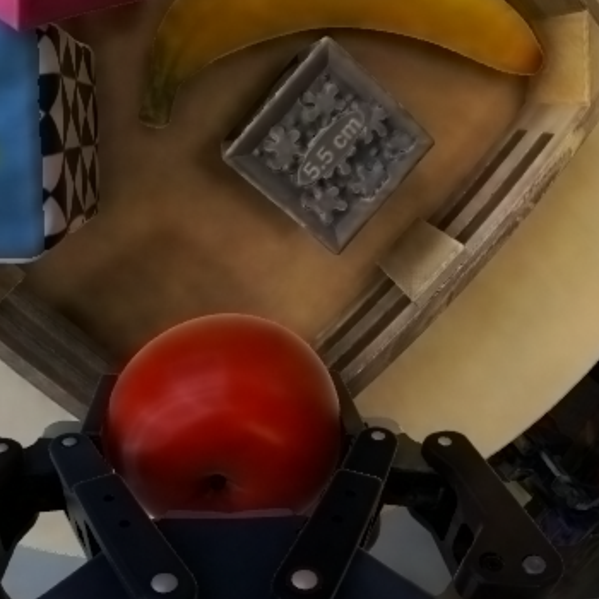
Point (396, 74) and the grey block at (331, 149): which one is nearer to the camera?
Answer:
Depth-wise, of point (396, 74) and the grey block at (331, 149), the nearer is the grey block at (331, 149).
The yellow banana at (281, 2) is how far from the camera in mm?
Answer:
From where the picture was taken, the yellow banana at (281, 2) is about 155 mm away.
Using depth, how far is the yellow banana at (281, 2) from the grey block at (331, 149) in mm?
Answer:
The yellow banana at (281, 2) and the grey block at (331, 149) sit about 58 mm from each other.
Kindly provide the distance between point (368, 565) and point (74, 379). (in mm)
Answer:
Taking depth into account, point (368, 565) and point (74, 379) are 157 mm apart.
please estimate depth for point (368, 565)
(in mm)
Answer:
Point (368, 565) appears at a camera distance of 96 mm.
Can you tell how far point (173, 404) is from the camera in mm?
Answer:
The image puts point (173, 404) at a depth of 127 mm.
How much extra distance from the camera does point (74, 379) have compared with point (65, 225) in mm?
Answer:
Point (74, 379) is more remote from the camera than point (65, 225) by 58 mm.
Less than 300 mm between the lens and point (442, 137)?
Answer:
Yep
